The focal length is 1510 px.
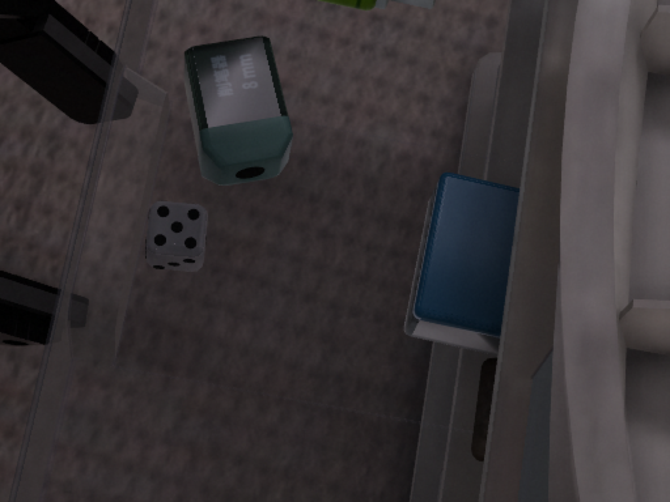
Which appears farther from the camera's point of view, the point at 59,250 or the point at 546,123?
the point at 59,250

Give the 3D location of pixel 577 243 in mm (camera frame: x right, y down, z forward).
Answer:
(42, -1, 258)

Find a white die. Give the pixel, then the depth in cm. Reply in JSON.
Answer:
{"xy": [173, 225], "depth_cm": 38.8}

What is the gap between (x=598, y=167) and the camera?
0.862ft

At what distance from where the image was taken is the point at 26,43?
1.241 feet

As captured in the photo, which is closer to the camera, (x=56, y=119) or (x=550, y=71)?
(x=550, y=71)

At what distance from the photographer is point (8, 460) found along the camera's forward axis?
45.4 centimetres

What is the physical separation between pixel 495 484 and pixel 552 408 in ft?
0.199

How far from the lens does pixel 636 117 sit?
28.8cm

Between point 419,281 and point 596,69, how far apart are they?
125mm

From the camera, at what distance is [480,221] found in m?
0.389

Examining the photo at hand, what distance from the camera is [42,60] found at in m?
0.384

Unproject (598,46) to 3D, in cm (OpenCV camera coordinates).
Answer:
(4.7, -3.7, 27.0)

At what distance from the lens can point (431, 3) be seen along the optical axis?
42.0 centimetres

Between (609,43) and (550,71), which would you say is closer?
(609,43)

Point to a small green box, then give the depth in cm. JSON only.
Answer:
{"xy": [250, 63], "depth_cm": 39.6}

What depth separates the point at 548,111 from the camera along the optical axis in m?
0.359

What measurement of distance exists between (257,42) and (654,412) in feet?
0.552
